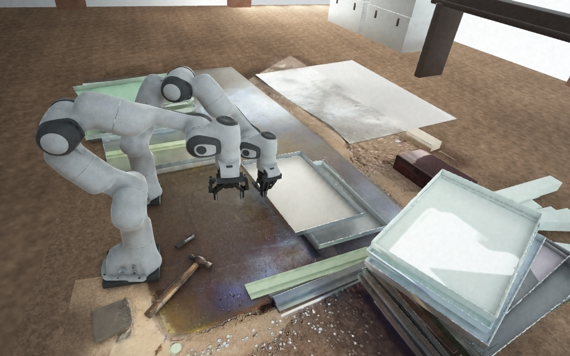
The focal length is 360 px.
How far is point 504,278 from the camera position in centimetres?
114.7

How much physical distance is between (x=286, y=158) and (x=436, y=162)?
89.6cm

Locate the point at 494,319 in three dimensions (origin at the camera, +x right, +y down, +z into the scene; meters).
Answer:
(0.585, 0.395, 1.005)

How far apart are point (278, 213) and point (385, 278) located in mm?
645

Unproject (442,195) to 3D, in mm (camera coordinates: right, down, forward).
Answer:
(647, 72, 1472)

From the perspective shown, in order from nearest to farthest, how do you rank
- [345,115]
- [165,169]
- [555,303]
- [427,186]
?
1. [555,303]
2. [427,186]
3. [165,169]
4. [345,115]

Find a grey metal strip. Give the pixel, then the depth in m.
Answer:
(304, 292), 1.417 m

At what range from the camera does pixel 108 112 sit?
1.01 metres

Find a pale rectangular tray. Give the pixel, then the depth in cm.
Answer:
[460,258], 120.0 cm

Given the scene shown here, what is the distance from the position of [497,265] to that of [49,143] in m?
1.41

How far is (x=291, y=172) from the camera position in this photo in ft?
6.58

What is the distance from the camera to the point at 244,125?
165.0 cm

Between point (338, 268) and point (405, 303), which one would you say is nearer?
point (405, 303)

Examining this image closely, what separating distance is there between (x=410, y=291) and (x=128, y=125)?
974 mm

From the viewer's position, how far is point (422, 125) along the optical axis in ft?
9.13

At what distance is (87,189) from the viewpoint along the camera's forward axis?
114.0 cm

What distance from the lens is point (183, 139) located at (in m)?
2.22

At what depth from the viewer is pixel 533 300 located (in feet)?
3.88

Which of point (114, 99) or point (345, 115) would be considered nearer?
point (114, 99)

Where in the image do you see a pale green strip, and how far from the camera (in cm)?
(273, 281), 144.5 cm
